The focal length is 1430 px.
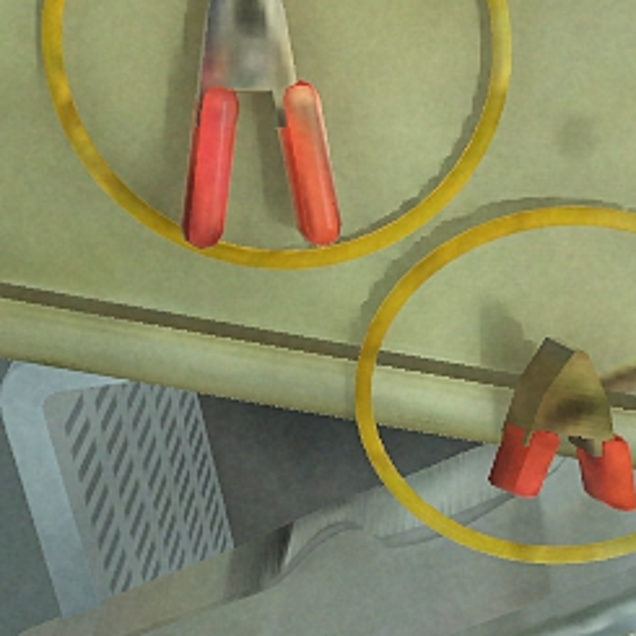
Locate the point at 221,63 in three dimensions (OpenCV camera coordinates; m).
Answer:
(-0.009, -0.025, 0.141)

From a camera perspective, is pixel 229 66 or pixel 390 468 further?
pixel 390 468

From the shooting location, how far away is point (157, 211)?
0.15 meters

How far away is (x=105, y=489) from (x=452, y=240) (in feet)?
1.95

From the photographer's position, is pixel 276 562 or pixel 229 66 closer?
pixel 229 66

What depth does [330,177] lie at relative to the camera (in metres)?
0.14

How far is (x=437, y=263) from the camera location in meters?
0.15

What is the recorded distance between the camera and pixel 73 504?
678mm

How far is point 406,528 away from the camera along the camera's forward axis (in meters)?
0.61

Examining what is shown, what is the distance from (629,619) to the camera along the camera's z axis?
476 millimetres

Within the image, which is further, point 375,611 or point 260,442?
point 260,442

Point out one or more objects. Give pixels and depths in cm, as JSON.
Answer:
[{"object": "red clip", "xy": [606, 468], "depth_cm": 15.9}]

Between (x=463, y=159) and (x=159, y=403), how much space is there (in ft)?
2.30

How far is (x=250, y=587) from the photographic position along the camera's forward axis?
2.105 feet

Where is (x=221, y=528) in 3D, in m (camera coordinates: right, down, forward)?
(-0.062, 0.137, 0.948)

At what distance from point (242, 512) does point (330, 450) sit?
0.08 metres

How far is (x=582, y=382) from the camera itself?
5.80 inches

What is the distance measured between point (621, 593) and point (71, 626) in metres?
0.31
